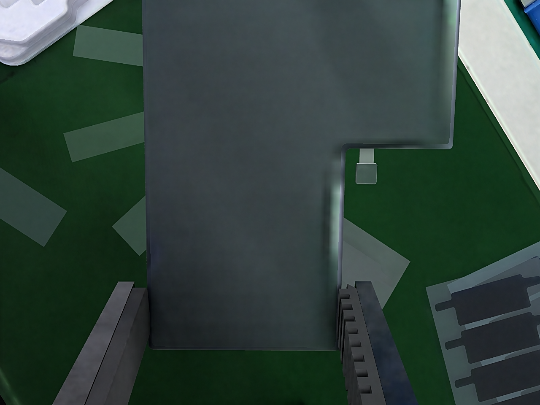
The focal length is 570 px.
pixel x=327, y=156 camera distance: 4.9 inches.
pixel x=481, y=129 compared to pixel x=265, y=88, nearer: Pixel x=265, y=88.
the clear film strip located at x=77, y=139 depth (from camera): 11.6 inches.
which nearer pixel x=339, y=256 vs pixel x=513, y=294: Pixel x=339, y=256.
